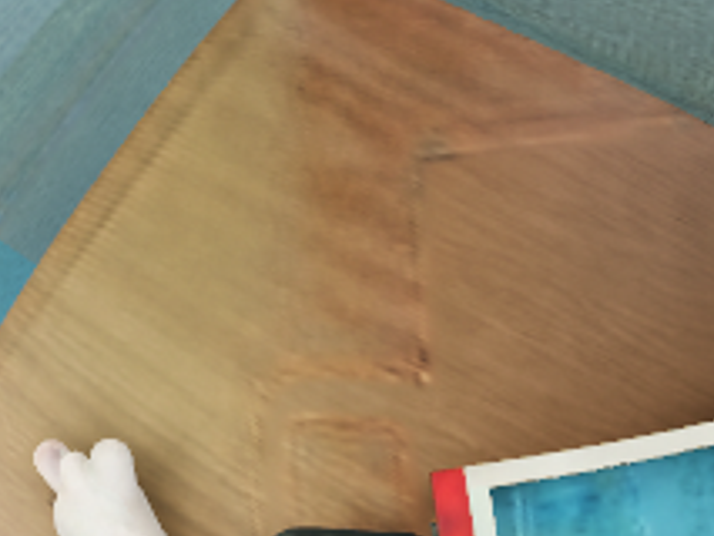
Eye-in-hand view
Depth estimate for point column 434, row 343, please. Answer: It's 289 millimetres away.
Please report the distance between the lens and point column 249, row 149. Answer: Somewhere near 324 millimetres.
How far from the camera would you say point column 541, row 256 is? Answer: Depth: 295 millimetres.
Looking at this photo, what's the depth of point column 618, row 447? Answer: Close to 188 millimetres.
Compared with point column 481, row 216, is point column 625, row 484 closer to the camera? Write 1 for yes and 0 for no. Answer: 1
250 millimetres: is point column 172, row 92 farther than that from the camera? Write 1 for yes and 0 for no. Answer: 1
